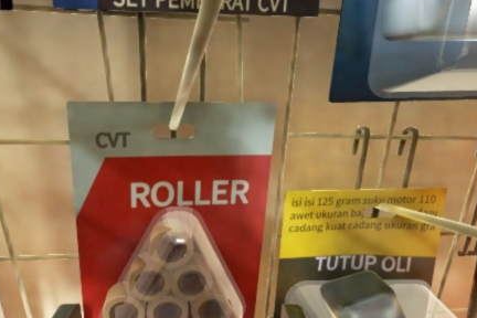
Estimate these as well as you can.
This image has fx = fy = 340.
Q: What two moves in the plane perpendicular to the gripper's axis would put the TCP in line with the wire rack at (292, 66)?
(A) 43 millimeters to the right, 97 millimeters up
(B) 43 millimeters to the left, 97 millimeters down
(C) 43 millimeters to the left, 97 millimeters up
(D) 43 millimeters to the right, 97 millimeters down
A: (A) 43 millimeters to the right, 97 millimeters up
Q: The point at (235, 148) relative to the end effector axis, up/down, as seen from the wrist camera?
(A) 66 millimeters up
(B) 66 millimeters down
A: (A) 66 millimeters up
Q: Measured only along the gripper's pointing direction, how far away from the fingertips is the wire rack at (292, 66)?
A: 16 millimeters
Q: How far across, left or right, is the point at (235, 148) from the jaws?
(A) 22 millimeters to the left
(B) 22 millimeters to the right
A: (B) 22 millimeters to the right
Q: How far must you still advance to be level with the point at (235, 148)?
A: 12 millimeters
